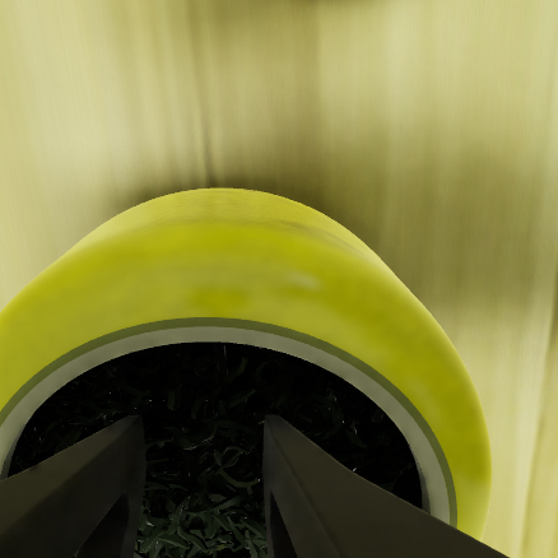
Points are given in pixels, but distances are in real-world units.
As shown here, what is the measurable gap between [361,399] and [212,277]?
46mm

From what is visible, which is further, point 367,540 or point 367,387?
point 367,387

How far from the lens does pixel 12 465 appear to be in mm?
100

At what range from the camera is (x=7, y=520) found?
0.035 metres

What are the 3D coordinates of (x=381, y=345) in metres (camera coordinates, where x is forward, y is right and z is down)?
(0.077, 0.017, 0.012)

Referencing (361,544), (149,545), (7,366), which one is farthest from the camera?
(149,545)

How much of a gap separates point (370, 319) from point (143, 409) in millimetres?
55

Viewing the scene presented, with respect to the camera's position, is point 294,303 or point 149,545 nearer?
point 294,303

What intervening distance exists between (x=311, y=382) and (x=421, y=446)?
0.027 meters

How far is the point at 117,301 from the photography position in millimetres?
70

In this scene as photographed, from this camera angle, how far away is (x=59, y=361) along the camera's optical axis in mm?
70

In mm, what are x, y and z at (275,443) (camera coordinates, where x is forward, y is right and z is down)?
(64, -1, 25)

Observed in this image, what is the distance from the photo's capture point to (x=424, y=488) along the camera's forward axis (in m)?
0.086

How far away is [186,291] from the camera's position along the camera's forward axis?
71 mm

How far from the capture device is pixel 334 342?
0.074m

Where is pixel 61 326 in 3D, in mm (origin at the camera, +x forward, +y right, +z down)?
(70, -38, 9)

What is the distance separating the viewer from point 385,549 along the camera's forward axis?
0.034 meters

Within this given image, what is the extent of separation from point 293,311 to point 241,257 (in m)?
0.013

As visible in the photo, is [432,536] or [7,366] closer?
[432,536]

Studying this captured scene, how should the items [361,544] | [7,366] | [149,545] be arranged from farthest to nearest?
[149,545], [7,366], [361,544]

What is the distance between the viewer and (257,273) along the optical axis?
0.073 meters

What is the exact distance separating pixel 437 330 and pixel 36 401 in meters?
0.076

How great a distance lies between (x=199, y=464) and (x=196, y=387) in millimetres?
20
